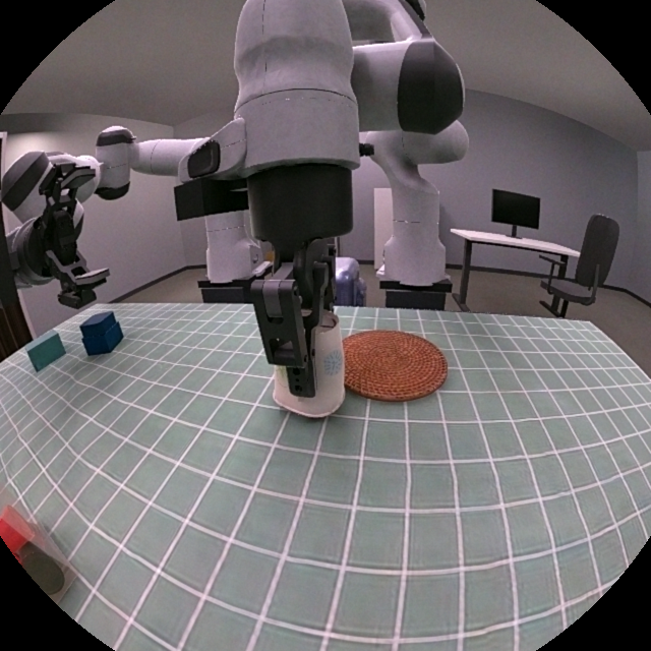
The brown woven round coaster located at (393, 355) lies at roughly 32.8 cm from the camera.
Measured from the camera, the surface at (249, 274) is 69.5 cm away.
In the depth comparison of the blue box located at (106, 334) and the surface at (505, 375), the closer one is the surface at (505, 375).
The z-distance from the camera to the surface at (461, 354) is 33.1 cm.
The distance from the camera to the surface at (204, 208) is 15.0 cm.
